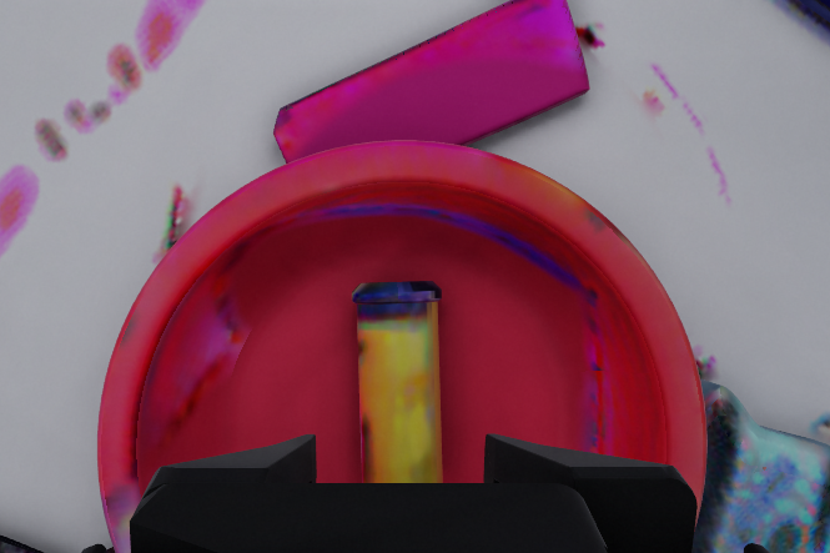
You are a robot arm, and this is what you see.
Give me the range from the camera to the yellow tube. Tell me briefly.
I'd estimate 26.8 centimeters.

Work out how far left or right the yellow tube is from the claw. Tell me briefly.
0.2 centimeters left, approximately.

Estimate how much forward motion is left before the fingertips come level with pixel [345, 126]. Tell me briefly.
Pixel [345, 126]: 10.0 centimeters.

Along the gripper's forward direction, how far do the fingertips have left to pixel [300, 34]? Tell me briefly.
Around 12.0 centimeters to go.

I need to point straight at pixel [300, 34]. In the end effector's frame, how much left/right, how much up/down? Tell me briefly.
You'd move 3.3 centimeters left and 10.6 centimeters up.

